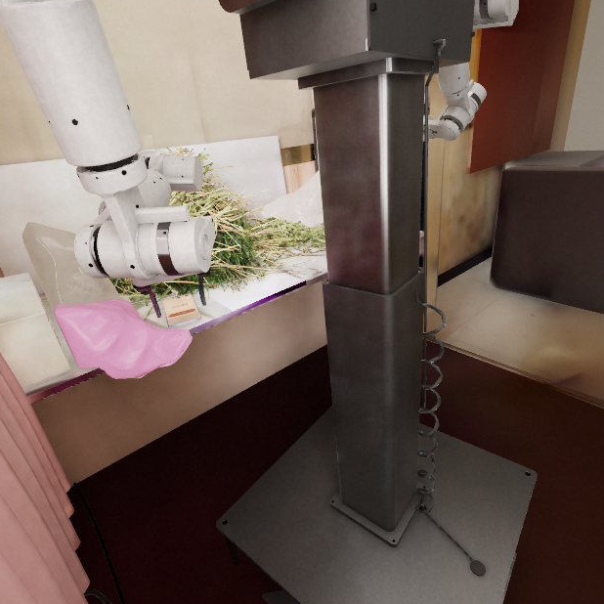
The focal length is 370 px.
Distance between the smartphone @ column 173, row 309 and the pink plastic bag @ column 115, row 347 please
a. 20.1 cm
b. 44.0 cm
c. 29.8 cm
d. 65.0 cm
a.
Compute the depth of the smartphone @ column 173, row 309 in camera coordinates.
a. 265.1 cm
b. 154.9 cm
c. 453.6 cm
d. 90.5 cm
d.
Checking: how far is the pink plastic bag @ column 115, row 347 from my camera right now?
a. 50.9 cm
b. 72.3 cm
b.
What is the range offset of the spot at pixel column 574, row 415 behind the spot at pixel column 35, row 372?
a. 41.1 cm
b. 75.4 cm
b.
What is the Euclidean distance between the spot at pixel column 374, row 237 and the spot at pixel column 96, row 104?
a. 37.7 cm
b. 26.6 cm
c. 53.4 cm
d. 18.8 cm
a.
